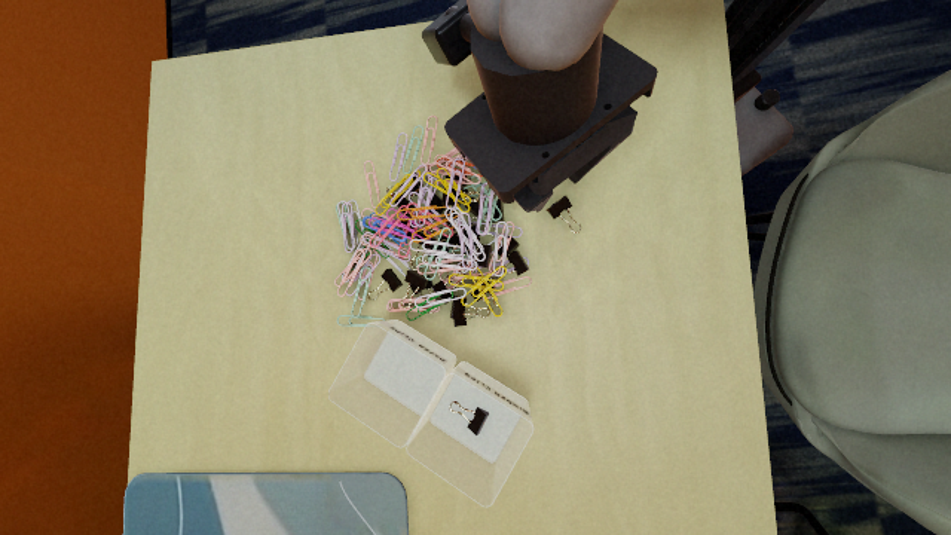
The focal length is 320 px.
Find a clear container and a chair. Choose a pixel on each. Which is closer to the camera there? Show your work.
Clear container: at (376, 393), depth ~ 28.8 cm
Chair: at (806, 513), depth ~ 83.8 cm
Depths: 28.8 < 83.8
Closer: clear container
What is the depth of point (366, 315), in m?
0.306
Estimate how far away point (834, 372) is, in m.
0.497
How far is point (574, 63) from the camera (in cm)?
12.8
